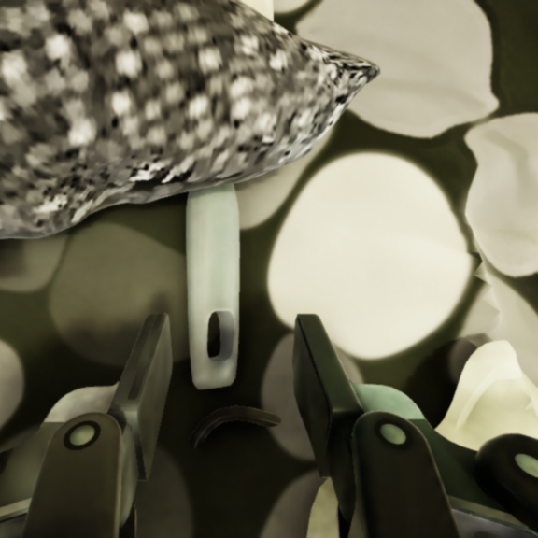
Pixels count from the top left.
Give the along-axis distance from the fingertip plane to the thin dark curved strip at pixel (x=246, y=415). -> 1.0 cm.
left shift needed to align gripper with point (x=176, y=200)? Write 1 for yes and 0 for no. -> 1
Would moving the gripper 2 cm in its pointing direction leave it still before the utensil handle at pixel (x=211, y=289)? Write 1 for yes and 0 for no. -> 1
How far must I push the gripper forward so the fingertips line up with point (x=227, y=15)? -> About 2.5 cm, forward only.
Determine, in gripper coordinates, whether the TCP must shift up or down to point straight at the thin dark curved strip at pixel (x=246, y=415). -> Go down.
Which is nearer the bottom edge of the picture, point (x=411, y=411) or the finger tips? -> Point (x=411, y=411) is closer to the bottom edge than the finger tips.
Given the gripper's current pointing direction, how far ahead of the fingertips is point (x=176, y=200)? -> 7.1 cm in the pointing direction.
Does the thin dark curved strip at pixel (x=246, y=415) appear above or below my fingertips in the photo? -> In the photo, the thin dark curved strip at pixel (x=246, y=415) is below the fingertips.
